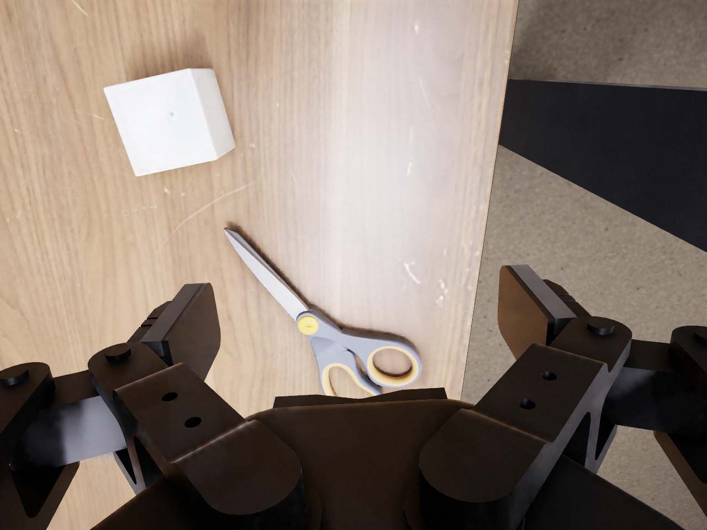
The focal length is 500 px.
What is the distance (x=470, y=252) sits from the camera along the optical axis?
384 mm

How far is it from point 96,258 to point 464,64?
31.0 centimetres

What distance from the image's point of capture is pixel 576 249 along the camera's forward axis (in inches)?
51.48

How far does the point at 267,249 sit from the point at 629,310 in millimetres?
1302

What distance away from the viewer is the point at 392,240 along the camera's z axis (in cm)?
38.1

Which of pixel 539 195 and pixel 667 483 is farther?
pixel 667 483

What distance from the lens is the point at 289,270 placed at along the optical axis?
0.390 m

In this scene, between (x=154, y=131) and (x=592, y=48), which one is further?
(x=592, y=48)

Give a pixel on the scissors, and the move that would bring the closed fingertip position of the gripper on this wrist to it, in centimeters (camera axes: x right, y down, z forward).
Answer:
[341,349], offset (-1.1, 5.9, 24.6)

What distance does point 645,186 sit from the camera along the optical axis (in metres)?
0.560

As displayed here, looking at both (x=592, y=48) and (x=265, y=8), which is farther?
(x=592, y=48)

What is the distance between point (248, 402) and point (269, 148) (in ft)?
0.732

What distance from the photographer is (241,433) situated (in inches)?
2.66

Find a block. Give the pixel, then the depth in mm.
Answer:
(181, 105), 294 mm

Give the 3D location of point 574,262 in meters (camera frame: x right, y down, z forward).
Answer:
(0.589, -0.007, 1.321)

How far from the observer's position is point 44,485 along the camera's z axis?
0.098 metres

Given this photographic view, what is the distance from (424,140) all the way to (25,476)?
30.8 cm

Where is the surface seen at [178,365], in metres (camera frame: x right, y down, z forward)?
(-0.032, 0.018, 0.090)

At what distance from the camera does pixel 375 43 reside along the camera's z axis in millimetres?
330
